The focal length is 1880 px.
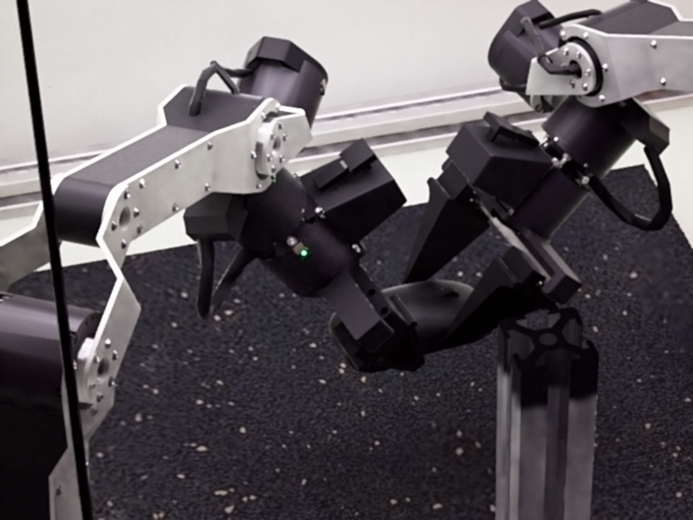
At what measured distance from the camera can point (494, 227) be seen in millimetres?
1654

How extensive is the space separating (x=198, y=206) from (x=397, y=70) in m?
0.60

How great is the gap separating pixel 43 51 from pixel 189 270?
234mm

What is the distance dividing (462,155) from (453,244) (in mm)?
108

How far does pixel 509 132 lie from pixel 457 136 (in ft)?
0.13

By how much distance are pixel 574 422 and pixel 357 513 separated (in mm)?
496

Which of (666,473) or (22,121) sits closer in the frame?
(666,473)

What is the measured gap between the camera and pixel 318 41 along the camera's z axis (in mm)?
1713

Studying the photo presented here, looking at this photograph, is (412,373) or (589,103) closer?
(589,103)

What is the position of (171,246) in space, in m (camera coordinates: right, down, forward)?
(-0.155, -0.012, 1.672)

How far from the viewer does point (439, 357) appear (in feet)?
5.01

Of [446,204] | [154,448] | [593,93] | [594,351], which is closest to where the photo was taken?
[594,351]

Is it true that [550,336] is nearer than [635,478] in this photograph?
Yes

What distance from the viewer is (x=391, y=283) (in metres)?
1.60

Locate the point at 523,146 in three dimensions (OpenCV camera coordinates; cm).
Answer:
(12.1, -7.8, 129.0)

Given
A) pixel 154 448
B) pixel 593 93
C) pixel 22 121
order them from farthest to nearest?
pixel 22 121 > pixel 154 448 > pixel 593 93

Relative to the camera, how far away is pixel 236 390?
1.51 meters

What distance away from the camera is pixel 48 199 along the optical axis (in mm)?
678

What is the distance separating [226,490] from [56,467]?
0.48 m

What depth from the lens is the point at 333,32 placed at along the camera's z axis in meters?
1.71

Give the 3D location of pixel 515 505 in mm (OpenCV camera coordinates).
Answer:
(86, 125, 960)

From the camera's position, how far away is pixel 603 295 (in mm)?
1579

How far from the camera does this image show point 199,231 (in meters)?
1.18
